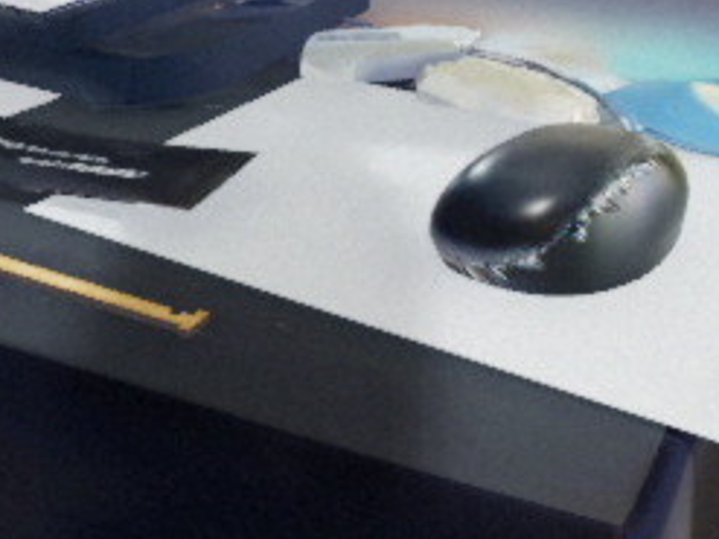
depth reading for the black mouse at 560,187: 336 millimeters.
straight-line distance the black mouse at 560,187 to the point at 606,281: 29 millimeters.
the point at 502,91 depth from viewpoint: 471 millimeters.
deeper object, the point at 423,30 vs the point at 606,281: The point at 423,30.
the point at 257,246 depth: 353 millimeters.
